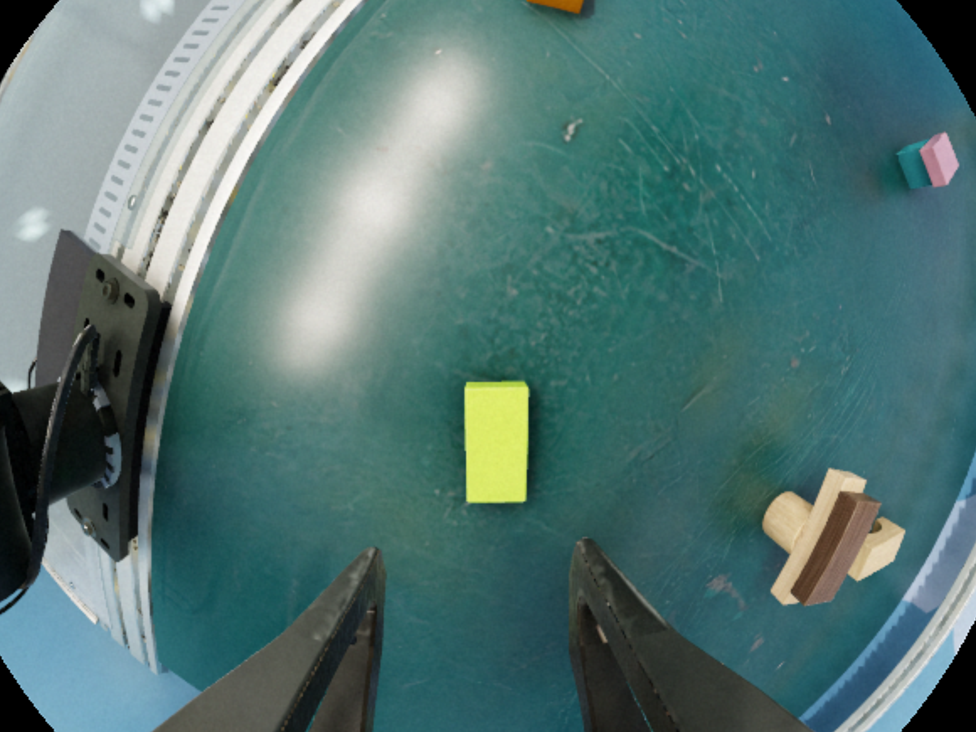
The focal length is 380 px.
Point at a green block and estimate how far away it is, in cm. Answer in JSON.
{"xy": [485, 408], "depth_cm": 14.7}
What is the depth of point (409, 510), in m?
0.168
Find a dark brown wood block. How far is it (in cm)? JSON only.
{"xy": [837, 542], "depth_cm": 10.9}
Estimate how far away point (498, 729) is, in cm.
19.6
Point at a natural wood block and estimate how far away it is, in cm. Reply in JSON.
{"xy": [811, 534], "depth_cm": 12.8}
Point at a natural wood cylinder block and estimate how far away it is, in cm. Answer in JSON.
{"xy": [776, 520], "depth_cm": 15.5}
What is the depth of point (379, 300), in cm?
15.5
